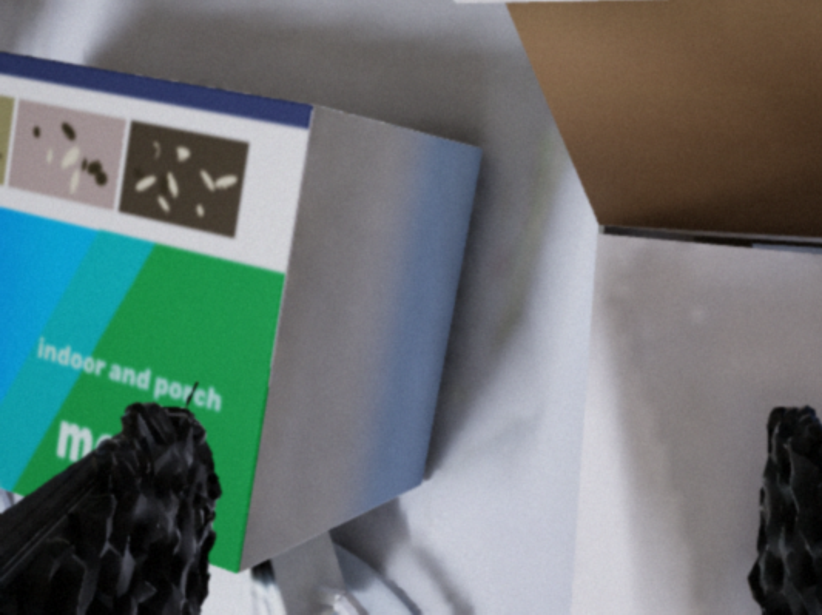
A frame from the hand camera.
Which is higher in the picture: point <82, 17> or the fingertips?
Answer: Point <82, 17>.
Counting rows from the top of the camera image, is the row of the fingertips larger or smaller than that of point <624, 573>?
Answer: Smaller.
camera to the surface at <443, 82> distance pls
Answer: 234 mm.
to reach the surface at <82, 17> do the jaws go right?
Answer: No.
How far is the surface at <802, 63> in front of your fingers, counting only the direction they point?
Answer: 25 mm.
